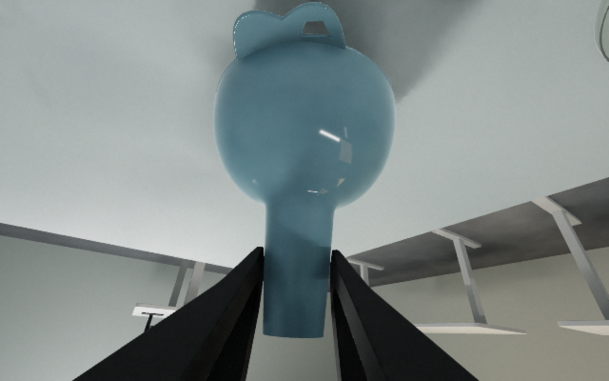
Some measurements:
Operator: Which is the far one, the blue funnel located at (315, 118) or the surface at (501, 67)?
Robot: the surface at (501, 67)
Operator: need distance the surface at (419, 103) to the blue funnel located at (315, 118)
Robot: 105 millimetres
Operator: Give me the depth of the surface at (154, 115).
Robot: 188 millimetres
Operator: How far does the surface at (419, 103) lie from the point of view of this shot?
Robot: 165 millimetres
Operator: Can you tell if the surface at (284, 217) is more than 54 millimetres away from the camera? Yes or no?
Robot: yes
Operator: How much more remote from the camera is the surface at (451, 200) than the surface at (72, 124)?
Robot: 69 millimetres
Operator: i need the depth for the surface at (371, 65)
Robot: 108 millimetres
